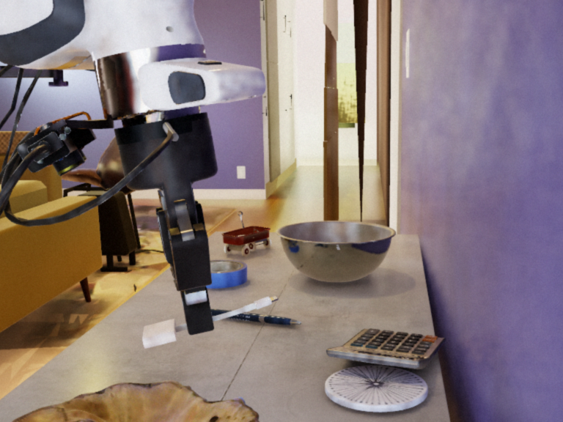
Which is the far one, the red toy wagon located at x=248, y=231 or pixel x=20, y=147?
the red toy wagon located at x=248, y=231

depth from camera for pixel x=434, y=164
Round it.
115 cm

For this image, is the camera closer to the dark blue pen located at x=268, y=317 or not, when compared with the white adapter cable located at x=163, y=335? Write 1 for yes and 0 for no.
0

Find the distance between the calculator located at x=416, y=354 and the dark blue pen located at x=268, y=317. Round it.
23 cm

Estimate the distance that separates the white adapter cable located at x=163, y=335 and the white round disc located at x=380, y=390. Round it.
25 cm

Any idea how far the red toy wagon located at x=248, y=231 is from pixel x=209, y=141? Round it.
85 cm

